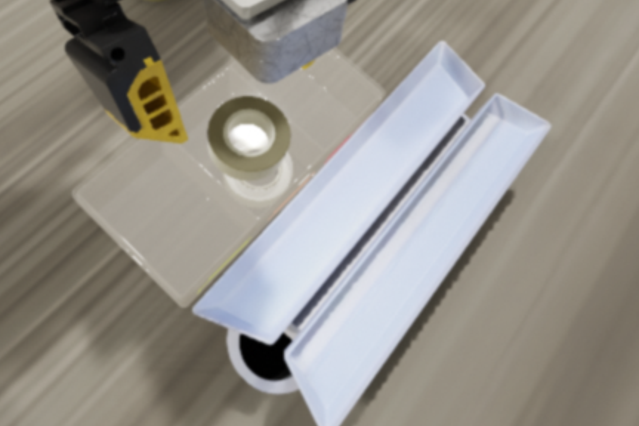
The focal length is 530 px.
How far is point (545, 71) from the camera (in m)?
0.505
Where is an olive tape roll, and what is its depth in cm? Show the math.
Location: (265, 114)
Opposite edges: (249, 96), (249, 180)
Size in pixels = 180 - 96 = 84 px
Actual size ~ 5.7 cm
Depth = focal length * actual size / size in pixels = 530 * 5.7 / 84 = 36.0 cm
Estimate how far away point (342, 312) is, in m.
0.331
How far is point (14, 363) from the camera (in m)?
0.342
